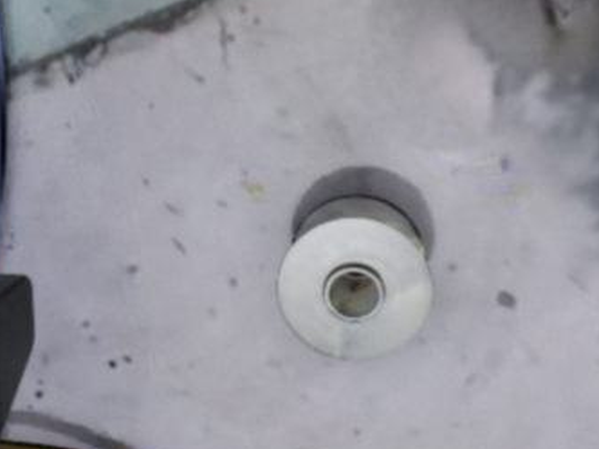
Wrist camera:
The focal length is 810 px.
breadth of the grey spool: 5 cm.
the grey spool distance from lens: 25 cm.
